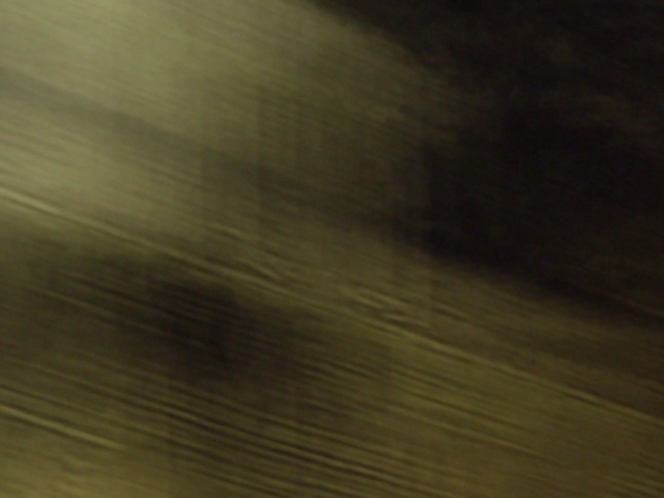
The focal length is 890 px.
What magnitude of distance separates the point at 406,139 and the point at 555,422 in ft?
0.217

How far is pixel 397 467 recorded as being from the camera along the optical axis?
178 mm

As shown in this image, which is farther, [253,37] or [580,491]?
[580,491]

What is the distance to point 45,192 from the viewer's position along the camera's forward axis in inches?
6.37

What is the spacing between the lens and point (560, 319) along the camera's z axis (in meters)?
0.178

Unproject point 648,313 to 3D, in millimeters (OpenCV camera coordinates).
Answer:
(65, 13, 181)

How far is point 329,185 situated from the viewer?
0.168 meters

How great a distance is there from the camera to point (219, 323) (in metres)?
0.169

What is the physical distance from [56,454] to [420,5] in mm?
108

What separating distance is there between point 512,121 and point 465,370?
50 millimetres

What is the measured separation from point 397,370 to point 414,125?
4.8cm

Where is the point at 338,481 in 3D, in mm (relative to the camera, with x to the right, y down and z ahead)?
(1, 46, 177)

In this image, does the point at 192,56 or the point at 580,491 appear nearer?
the point at 192,56

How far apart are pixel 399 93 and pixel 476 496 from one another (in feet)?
0.272

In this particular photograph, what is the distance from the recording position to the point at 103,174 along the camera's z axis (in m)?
0.163

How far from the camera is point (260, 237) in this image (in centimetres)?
16.8

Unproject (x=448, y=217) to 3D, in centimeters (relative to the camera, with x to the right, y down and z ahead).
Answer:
(2.3, -0.6, 17.2)

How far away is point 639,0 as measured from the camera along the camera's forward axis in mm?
171

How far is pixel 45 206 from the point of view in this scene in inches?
6.38
